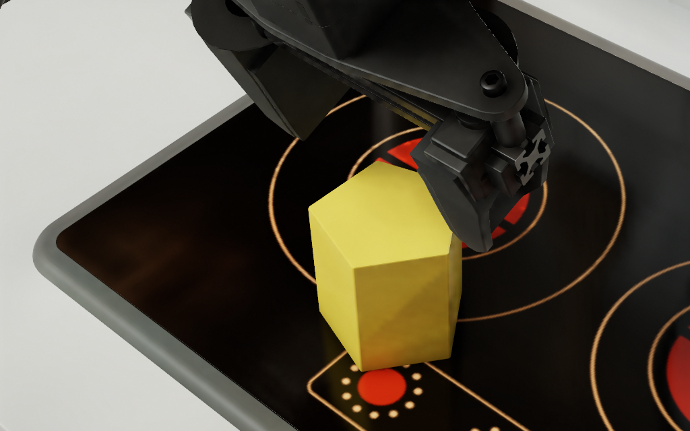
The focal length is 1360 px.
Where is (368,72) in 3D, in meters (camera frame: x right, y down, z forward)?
(0.005, -0.029, 0.277)

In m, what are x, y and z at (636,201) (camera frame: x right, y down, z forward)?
(0.087, -0.004, 0.407)

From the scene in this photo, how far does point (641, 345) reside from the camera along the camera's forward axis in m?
0.367

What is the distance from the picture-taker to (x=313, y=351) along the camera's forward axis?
1.222 ft

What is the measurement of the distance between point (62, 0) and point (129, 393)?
19.5 centimetres

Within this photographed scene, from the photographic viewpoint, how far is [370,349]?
1.181ft

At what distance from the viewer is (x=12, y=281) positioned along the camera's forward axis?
404 millimetres

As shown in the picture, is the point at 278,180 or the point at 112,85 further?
the point at 112,85

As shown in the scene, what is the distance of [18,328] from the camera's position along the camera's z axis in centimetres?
39.0

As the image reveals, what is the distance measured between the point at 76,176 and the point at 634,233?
176mm

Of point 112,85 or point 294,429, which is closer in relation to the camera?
point 294,429

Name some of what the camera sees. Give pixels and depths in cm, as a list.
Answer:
- yellow block (374,280): 34.2 cm

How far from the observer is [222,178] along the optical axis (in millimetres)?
426

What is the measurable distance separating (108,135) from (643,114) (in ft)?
0.573

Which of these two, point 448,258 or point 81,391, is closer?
point 448,258

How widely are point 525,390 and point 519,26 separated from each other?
16.2 centimetres

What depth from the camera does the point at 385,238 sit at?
1.131 feet

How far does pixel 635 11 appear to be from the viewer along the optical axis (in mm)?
482
